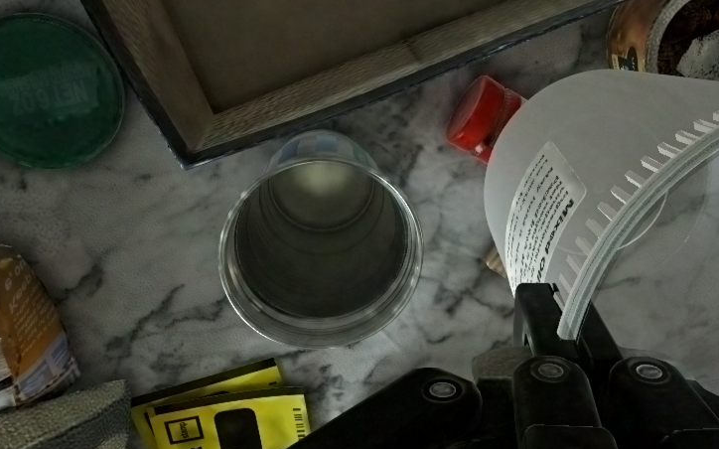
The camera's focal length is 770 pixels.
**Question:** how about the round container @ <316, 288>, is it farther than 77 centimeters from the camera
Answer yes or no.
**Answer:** no

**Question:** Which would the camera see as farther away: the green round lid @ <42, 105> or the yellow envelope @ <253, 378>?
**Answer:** the yellow envelope

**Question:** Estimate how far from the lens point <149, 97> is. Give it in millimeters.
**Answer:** 350 millimeters

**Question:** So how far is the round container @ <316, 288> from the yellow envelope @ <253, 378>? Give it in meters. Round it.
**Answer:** 0.13 meters

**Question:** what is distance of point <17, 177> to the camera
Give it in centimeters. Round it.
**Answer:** 47 centimeters

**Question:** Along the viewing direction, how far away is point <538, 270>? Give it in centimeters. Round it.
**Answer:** 18 centimeters

